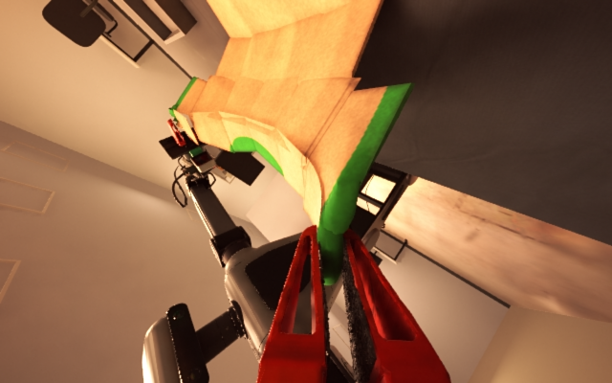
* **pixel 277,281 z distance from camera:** 44.0 centimetres
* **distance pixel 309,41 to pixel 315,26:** 1.5 centimetres
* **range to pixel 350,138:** 11.8 centimetres
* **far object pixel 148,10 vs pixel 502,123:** pixel 148,10
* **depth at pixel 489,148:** 20.7 centimetres
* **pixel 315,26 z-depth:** 19.1 centimetres
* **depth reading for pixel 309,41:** 19.5 centimetres
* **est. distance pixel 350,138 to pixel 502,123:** 17.7 centimetres
